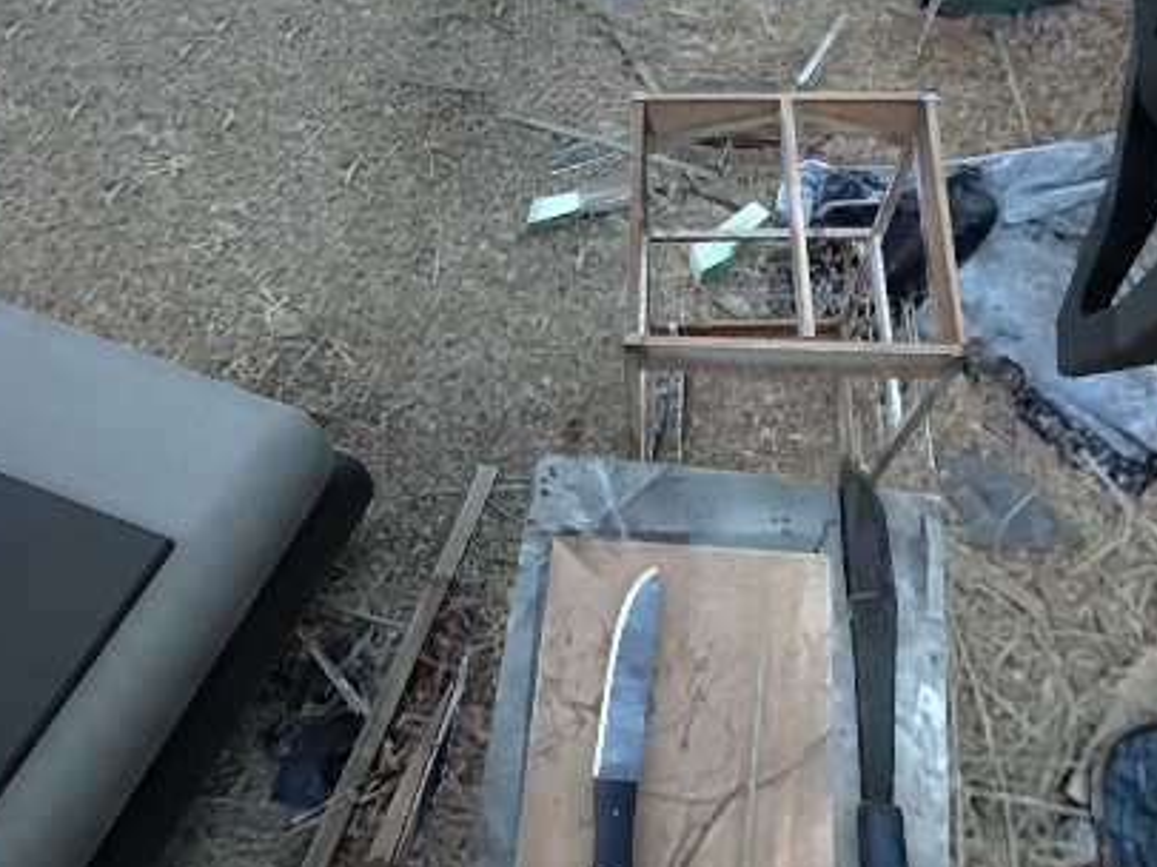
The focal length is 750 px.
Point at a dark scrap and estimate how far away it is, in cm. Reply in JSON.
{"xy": [300, 728], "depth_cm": 65.2}
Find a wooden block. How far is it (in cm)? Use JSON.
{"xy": [713, 597], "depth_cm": 50.4}
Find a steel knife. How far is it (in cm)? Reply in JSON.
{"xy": [611, 859], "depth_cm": 44.1}
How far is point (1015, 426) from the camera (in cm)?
86.4
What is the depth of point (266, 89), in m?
1.007
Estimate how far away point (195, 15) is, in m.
1.056
